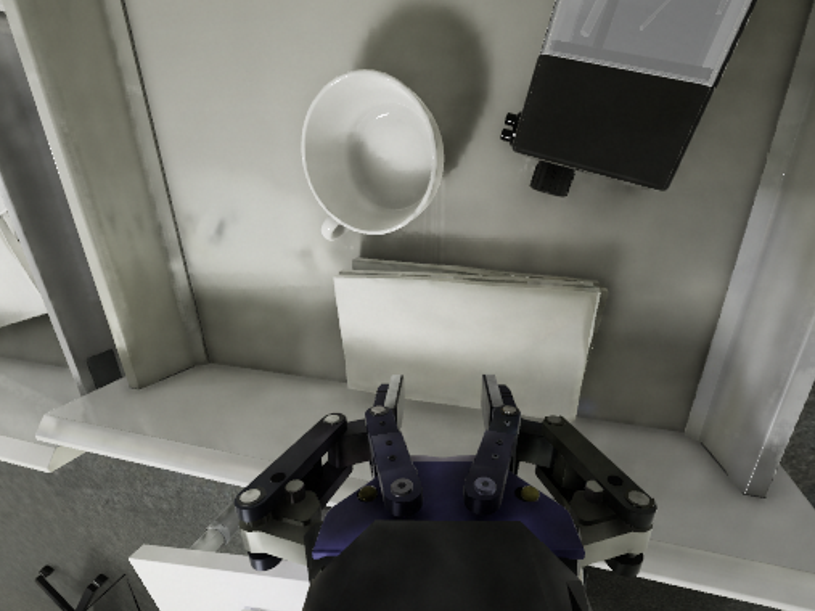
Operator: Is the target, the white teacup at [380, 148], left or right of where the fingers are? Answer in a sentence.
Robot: In the photo, the white teacup at [380, 148] is found to the left of the gripper.
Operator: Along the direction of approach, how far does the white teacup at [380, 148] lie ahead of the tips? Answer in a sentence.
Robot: Measured along the approach axis, the fingertips are short of the white teacup at [380, 148] by 0.144 metres.
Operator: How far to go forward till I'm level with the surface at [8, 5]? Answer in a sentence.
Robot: Projected onto the approach axis, the distance from the fingertips to the surface at [8, 5] comes to 0.146 metres.
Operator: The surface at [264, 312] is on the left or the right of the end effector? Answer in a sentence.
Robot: The lateral correction needed for the surface at [264, 312] is to the left.
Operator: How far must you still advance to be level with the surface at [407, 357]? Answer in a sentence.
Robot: For the fingertips to be even with the surface at [407, 357], the arm must advance 0.109 metres.
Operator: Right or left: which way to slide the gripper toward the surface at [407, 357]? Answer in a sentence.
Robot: The side of the gripper that the surface at [407, 357] is on is the left.
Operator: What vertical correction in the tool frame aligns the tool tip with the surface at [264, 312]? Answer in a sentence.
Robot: The up/down offset of the surface at [264, 312] from the tool axis, in the gripper's own frame, is 0.014 metres down.
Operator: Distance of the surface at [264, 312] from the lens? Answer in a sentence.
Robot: The surface at [264, 312] appears at a camera distance of 0.404 metres.
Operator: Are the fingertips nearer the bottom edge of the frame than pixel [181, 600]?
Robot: No.
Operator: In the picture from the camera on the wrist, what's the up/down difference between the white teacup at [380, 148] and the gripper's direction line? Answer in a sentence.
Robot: The vertical component of the white teacup at [380, 148]'s offset from the gripper axis, in the wrist image, is 0.130 metres up.
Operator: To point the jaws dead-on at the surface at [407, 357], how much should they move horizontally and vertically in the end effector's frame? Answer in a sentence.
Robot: The sideways and vertical offset from the gripper's axis to the surface at [407, 357] is 0.029 metres left and 0.028 metres down.
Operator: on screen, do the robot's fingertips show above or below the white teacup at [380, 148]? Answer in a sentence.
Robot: In the image, the robot's fingertips are below the white teacup at [380, 148].
